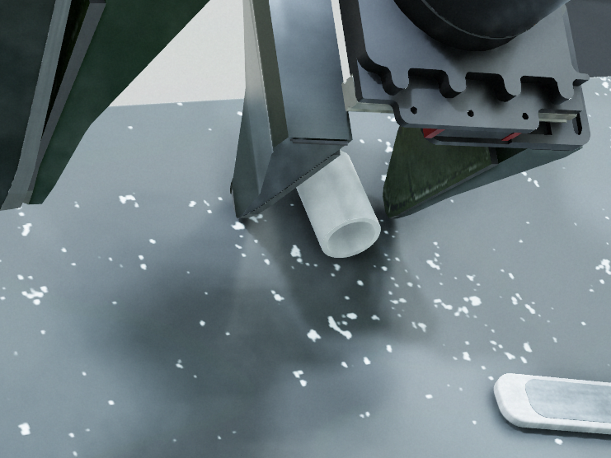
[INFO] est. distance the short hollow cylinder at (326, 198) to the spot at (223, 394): 8.5 centimetres
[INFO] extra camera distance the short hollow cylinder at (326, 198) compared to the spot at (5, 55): 27.1 centimetres
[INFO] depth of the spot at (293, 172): 53.5 centimetres
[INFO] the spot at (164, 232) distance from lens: 55.9 centimetres
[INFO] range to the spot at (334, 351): 55.4 centimetres
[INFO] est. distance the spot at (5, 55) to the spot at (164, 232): 25.8 centimetres
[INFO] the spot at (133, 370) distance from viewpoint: 51.5 centimetres
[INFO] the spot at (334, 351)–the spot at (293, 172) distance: 6.1 centimetres
